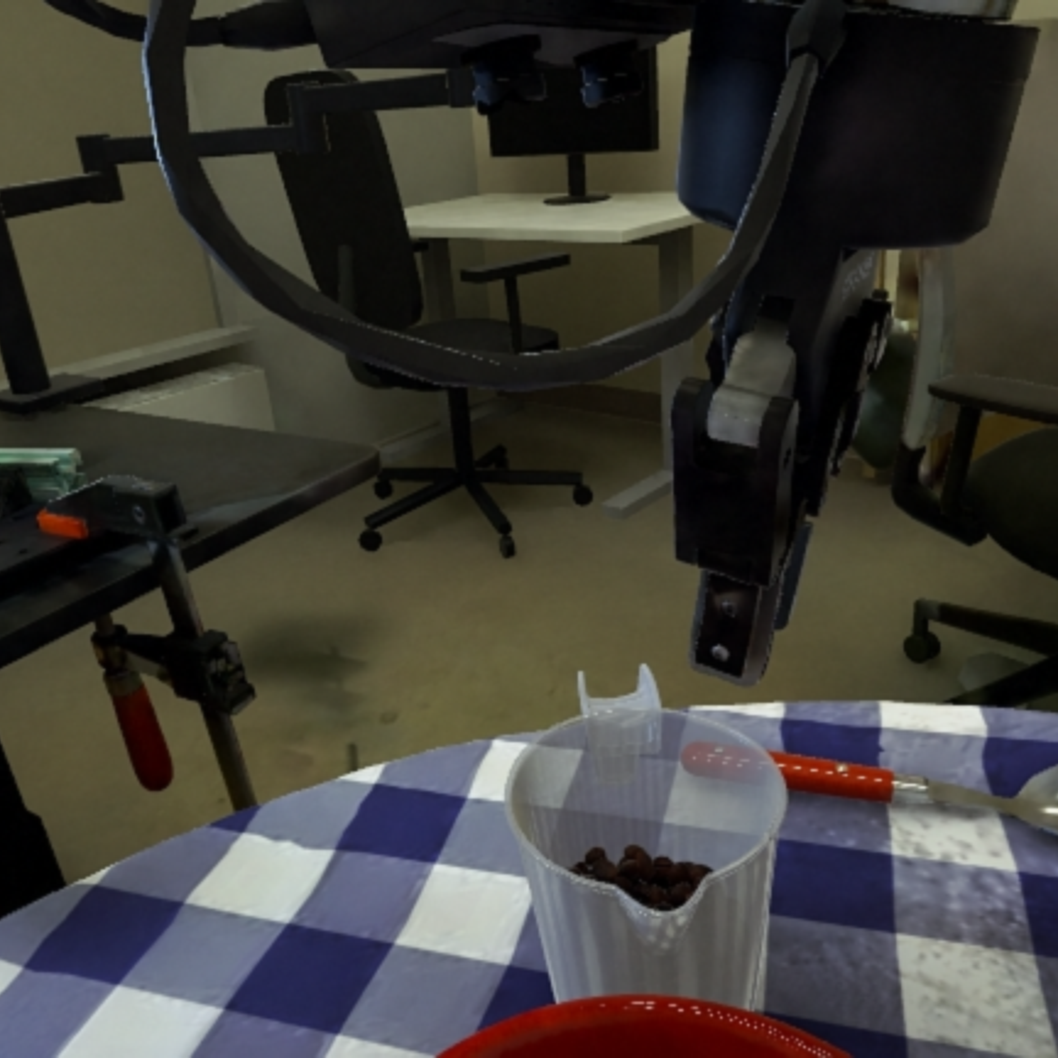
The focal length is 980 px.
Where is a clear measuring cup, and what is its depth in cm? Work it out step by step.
Position in the image: (586, 926)
Edge pixels: (511, 830), (776, 840)
Size in the image = sqrt((776 - 511)**2 + (840 - 830)**2) = 265 px
Real size ~ 7.3 cm
Distance = focal length * real size / size in the image = 980 * 7.3 / 265 = 27.0 cm
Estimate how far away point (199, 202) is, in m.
0.132
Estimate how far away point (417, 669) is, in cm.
195.4
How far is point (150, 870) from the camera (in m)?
0.399
